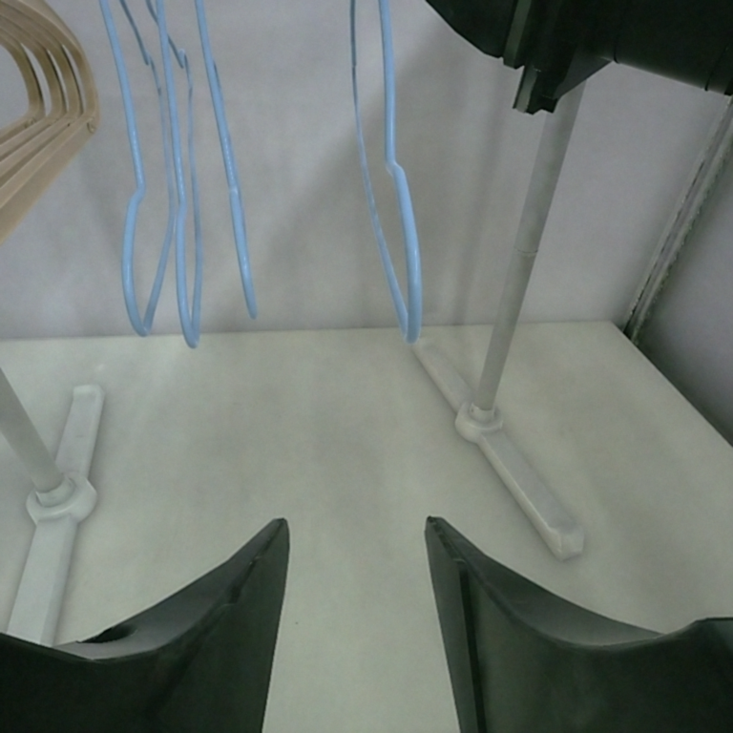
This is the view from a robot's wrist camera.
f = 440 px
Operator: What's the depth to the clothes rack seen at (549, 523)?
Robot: 46 centimetres
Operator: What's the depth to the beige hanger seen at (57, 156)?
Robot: 31 centimetres
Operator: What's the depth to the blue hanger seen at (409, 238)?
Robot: 12 centimetres
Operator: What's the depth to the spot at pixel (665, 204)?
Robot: 68 centimetres
